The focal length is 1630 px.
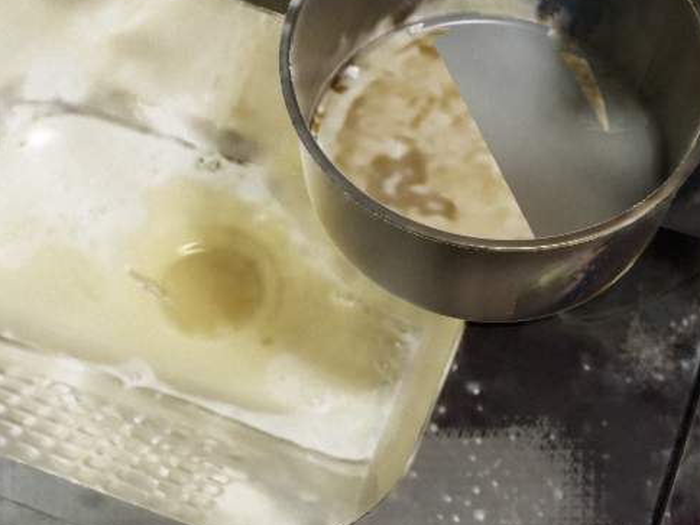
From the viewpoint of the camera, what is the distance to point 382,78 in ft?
3.026

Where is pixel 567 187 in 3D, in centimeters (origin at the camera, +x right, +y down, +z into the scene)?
(11.9, -4.1, 89.0)

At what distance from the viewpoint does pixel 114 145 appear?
1131 millimetres

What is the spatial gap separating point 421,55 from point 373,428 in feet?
0.820

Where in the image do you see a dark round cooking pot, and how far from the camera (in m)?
(580, 48), 0.934 m

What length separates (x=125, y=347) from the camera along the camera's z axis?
1.064 m

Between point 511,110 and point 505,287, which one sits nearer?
point 505,287

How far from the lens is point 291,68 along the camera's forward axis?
81.1 cm

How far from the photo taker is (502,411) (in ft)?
2.739

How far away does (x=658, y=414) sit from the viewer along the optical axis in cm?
83.8

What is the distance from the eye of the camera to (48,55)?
1.099m

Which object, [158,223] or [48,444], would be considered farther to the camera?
[158,223]

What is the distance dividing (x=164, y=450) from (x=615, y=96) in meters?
0.340

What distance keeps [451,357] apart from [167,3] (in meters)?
0.318

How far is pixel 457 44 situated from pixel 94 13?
10.11 inches

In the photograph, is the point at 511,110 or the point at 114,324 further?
the point at 114,324

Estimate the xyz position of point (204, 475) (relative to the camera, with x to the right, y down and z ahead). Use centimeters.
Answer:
(-8.6, 12.6, 96.6)

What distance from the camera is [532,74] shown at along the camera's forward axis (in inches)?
36.47
